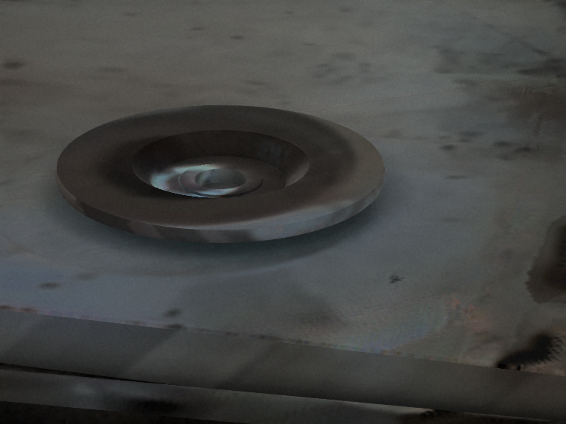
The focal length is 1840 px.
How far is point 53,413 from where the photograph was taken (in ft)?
1.463

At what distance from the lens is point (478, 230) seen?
541 mm

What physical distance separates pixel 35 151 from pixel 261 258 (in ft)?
0.353

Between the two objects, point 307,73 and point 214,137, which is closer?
point 214,137

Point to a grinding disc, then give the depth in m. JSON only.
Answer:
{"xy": [291, 151], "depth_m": 0.572}

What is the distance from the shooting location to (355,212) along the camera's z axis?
53.4 centimetres

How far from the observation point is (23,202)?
0.556 m

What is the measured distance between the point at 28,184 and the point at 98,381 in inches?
4.36

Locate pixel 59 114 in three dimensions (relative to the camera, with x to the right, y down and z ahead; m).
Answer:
(-0.076, -0.033, 0.624)

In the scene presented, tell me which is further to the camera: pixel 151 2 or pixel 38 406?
pixel 151 2

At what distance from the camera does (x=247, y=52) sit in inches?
26.94

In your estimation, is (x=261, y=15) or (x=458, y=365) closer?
(x=458, y=365)

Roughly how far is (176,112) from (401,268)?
0.381 ft

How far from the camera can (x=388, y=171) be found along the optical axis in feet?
1.905

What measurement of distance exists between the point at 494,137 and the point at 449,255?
94 millimetres

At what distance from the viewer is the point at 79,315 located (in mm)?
488

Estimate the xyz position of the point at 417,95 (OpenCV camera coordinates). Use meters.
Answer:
(0.047, -0.041, 0.644)

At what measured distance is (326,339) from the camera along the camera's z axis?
1.565 ft
